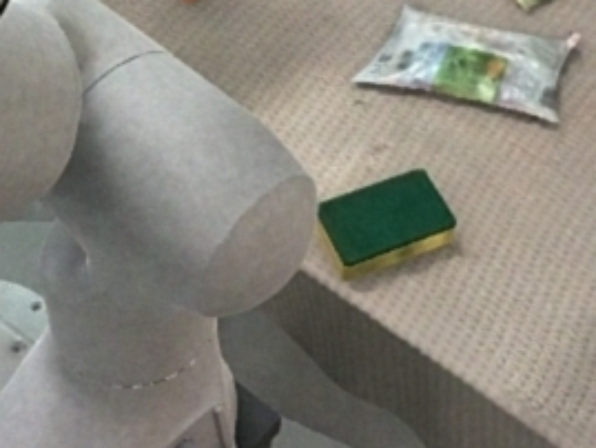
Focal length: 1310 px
Nearer to camera: pixel [47, 442], or the green yellow block near [402, 233]? -> pixel [47, 442]
Estimate depth: pixel [65, 56]. I need it in metres. No need to be exact. Just the number. -> 0.61
distance from camera to pixel [107, 216] in metres? No need to be exact. Just the number. -> 0.68
